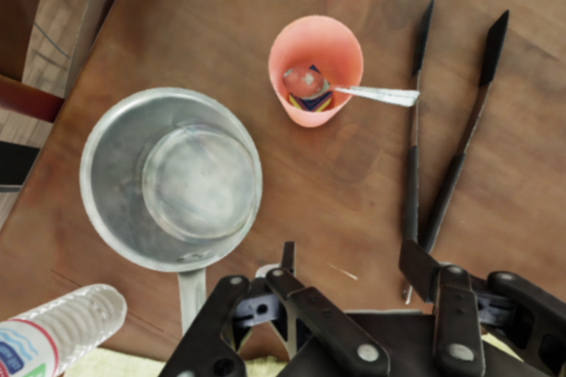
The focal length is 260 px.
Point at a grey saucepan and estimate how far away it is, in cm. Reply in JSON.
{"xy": [163, 149], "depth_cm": 29.0}
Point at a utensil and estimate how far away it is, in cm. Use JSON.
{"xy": [301, 88], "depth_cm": 24.5}
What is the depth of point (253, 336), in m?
0.313
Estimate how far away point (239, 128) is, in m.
0.215
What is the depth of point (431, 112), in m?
0.293
